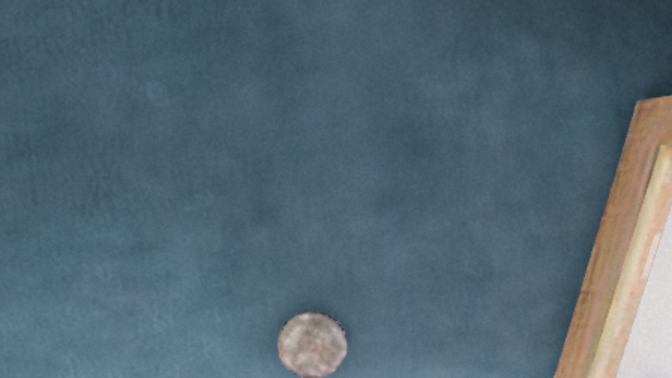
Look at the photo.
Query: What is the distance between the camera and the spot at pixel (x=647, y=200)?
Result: 14.5 centimeters.
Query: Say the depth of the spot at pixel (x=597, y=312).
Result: 15.0 centimeters.
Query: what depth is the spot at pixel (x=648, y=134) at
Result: 14.9 centimeters.
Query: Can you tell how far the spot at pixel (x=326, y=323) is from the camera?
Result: 14.8 centimeters.
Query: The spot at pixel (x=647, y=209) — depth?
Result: 14.5 centimeters.
